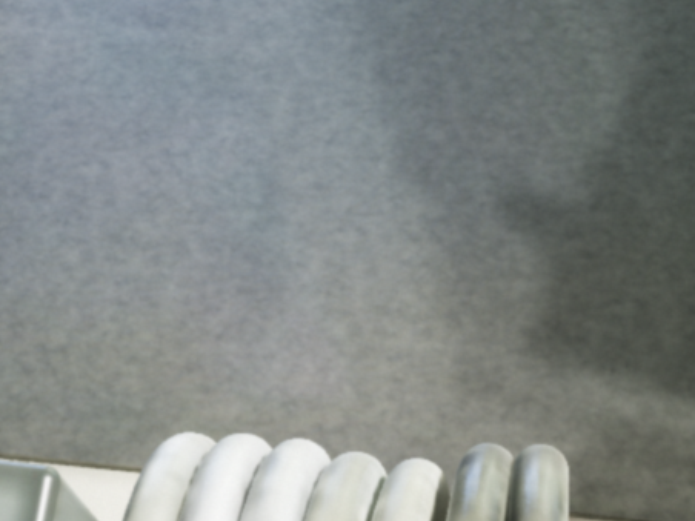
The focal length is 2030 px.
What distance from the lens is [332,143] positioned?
216.0 cm

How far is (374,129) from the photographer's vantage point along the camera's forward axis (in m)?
2.17

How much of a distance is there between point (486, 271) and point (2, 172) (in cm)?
52.8

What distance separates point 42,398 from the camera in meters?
1.93

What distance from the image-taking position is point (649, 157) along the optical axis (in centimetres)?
213.2

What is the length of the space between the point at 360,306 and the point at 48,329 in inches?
12.12

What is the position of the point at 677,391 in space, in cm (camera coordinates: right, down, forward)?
(31.0, 12.3, 191.7)

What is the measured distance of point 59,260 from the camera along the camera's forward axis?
2055 mm

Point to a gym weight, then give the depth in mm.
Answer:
[538, 511], 494 mm

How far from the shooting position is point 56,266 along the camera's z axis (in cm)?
204.9

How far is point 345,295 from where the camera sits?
201.1 cm

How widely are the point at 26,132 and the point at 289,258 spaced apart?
0.35m

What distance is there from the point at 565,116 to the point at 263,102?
0.33m

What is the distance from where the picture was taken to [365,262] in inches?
80.37

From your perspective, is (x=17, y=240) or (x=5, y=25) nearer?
(x=17, y=240)

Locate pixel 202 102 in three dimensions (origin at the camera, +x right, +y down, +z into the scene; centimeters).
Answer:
(-15.8, -17.3, 221.1)

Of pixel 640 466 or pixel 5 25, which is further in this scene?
pixel 5 25
